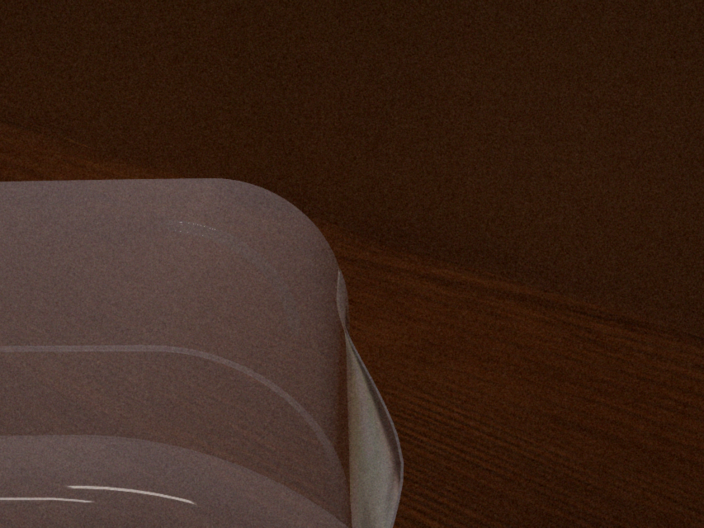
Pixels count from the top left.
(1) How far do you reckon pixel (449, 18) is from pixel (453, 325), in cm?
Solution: 11.3 cm.
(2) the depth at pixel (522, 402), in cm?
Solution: 28.5 cm.
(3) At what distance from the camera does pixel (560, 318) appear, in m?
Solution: 0.330 m.
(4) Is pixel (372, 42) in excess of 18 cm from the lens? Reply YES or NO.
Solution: YES.
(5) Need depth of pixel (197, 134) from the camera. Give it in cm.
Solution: 45.3 cm.
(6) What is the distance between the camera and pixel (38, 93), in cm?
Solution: 53.9 cm.
